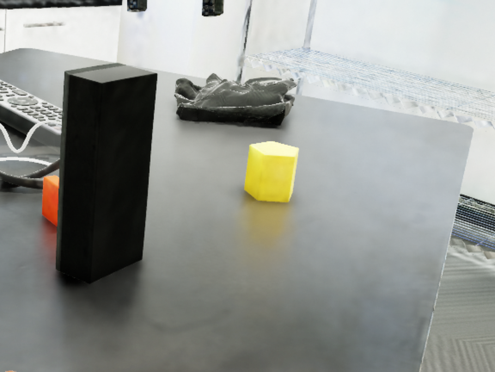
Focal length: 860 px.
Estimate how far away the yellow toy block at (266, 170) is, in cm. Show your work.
True size: about 4.1 cm
Endpoints: (246, 168), (294, 174)
Size in pixels = sqrt((294 - 246)^2 + (174 - 168)^2) = 48 px
Depth = focal length * true size / size in pixels = 860 * 4.1 / 48 = 73.5 cm
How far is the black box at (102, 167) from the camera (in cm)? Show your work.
True size: about 13.3 cm
Endpoints: (94, 282), (111, 63)
Size in pixels = sqrt((111 - 94)^2 + (282 - 63)^2) = 220 px
Depth = focal length * true size / size in pixels = 860 * 13.3 / 220 = 52.0 cm
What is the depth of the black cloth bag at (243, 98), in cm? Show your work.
True size: about 13.1 cm
Endpoints: (174, 96), (293, 101)
Size in pixels = sqrt((293 - 174)^2 + (101 - 96)^2) = 119 px
Depth = focal length * true size / size in pixels = 860 * 13.1 / 119 = 94.7 cm
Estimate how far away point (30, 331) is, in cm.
46.5
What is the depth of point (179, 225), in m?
0.63
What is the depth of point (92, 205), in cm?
50.6
